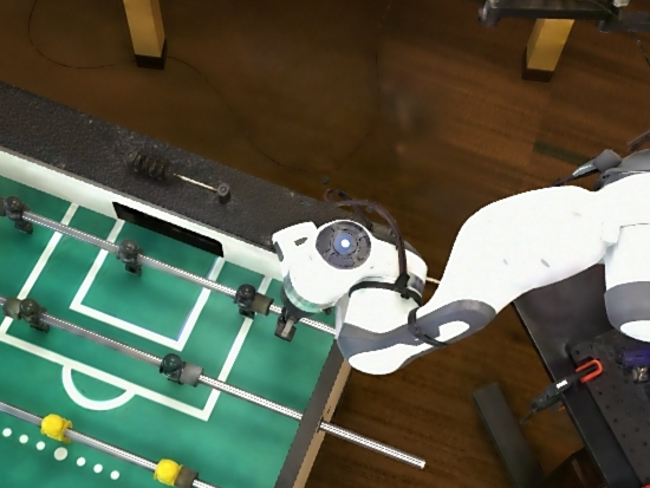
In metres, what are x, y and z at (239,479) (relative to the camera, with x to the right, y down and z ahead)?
(-0.135, 0.370, 1.497)

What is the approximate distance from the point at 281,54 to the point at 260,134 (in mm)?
272

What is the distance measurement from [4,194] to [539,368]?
136.0 centimetres

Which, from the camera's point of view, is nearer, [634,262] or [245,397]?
[634,262]

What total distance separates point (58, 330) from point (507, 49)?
170.1 centimetres

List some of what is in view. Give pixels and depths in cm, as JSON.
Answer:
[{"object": "goalie foosball stick", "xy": [247, 298], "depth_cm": 151.0}]

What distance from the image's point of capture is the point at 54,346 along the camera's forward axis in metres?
1.576

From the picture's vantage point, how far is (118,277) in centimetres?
163.1

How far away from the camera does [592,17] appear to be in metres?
1.325

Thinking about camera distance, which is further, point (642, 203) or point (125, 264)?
point (125, 264)

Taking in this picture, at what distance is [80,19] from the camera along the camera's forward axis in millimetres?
2760

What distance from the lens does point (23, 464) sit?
1496 mm

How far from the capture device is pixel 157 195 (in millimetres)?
1571

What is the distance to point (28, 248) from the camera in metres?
1.647

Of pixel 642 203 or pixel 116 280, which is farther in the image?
pixel 116 280

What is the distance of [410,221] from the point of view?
2.528 metres

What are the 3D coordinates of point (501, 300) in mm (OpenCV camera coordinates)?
(208, 67, 1103)

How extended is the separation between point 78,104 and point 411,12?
1.005m
